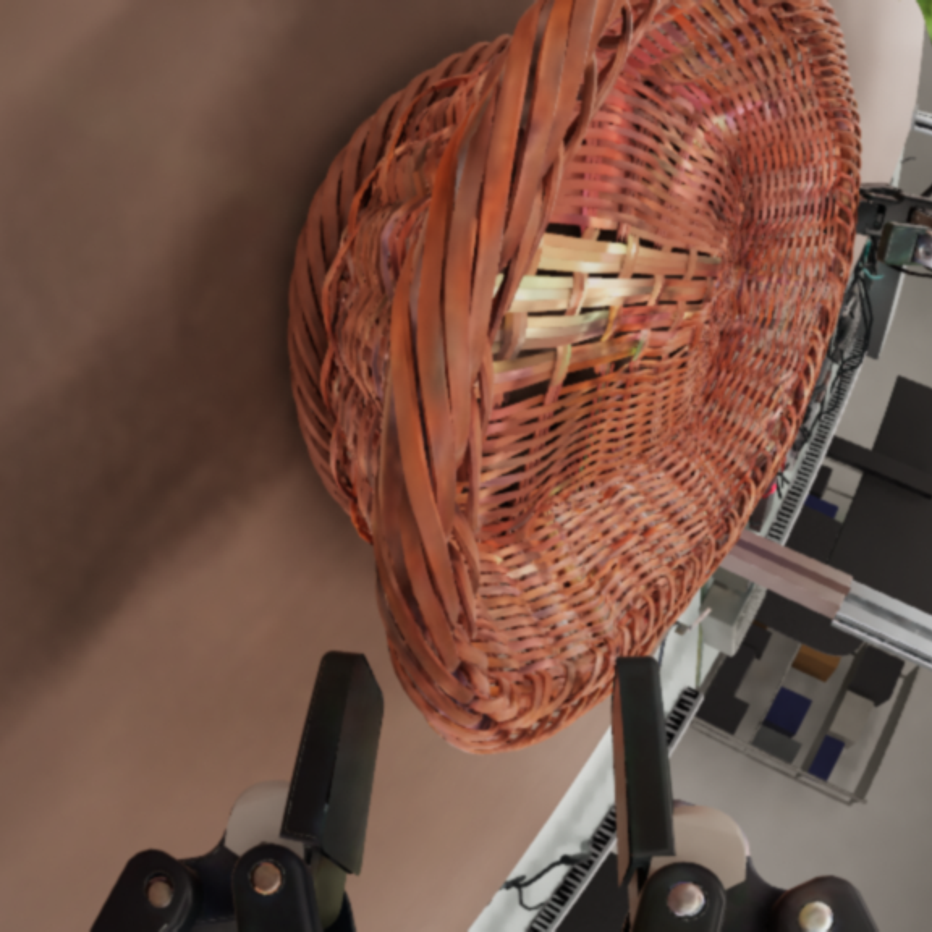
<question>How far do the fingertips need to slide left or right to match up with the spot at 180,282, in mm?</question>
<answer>Left by 62 mm.</answer>
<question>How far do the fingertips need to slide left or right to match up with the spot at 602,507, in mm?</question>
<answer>Right by 30 mm.</answer>
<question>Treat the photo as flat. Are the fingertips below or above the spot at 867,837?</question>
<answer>Above.</answer>
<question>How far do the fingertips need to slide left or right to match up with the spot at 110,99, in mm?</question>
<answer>Left by 64 mm.</answer>
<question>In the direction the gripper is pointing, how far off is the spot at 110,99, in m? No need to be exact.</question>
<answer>~0.03 m.</answer>
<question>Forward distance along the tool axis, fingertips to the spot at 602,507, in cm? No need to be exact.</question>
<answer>~14 cm.</answer>
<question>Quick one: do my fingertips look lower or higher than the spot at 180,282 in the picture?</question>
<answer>Lower.</answer>
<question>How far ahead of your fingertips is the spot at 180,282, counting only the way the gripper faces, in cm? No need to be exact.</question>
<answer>~4 cm.</answer>
